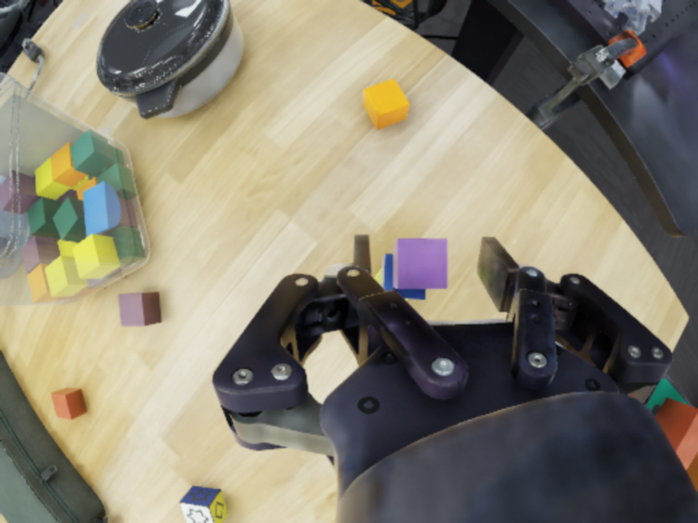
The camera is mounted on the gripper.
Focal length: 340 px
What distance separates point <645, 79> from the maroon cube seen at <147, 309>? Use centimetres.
47.8 centimetres

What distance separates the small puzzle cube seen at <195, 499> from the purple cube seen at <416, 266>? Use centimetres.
26.2 centimetres

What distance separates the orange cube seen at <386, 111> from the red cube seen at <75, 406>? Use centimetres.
37.9 centimetres

